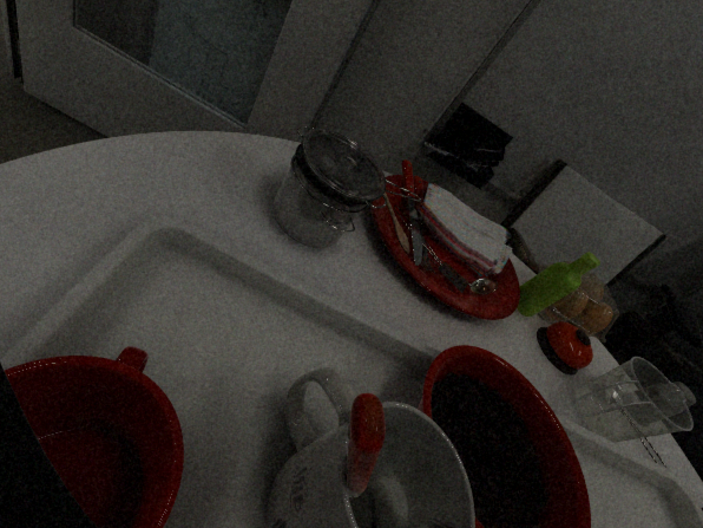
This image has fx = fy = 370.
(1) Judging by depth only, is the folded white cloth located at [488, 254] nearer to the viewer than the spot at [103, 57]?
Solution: yes
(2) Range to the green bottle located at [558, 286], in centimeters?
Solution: around 50.4 centimeters
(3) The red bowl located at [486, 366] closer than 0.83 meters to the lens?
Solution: yes
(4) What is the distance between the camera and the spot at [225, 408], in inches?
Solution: around 10.0 inches
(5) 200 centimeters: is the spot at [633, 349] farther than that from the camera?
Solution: no
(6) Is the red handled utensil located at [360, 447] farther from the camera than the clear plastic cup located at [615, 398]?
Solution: no
